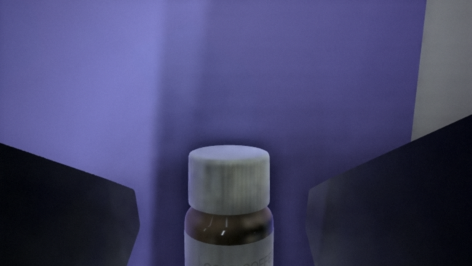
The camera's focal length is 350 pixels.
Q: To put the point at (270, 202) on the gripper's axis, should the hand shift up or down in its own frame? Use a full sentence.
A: In the gripper's own frame, the vertical direction toward the point at (270, 202) is down.
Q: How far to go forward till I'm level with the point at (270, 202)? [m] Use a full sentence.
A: Counting only the direction the gripper points, the point at (270, 202) is ahead of the jaw tips by 0.017 m.
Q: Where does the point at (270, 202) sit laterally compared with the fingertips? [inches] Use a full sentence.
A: The left-right offset of the point at (270, 202) with respect to the end effector is 0.5 in to the right.
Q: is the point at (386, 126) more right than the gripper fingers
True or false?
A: True.
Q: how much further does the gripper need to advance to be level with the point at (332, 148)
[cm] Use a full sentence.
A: The along-axis distance from the fingertips to the point at (332, 148) works out to 2.3 cm.
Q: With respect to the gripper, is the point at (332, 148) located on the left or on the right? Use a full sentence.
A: Horizontally, the point at (332, 148) is offset from the gripper to the right.
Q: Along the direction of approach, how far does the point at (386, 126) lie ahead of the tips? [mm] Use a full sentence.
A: The remaining forward travel before the fingers are even with the point at (386, 126) is 25 mm.
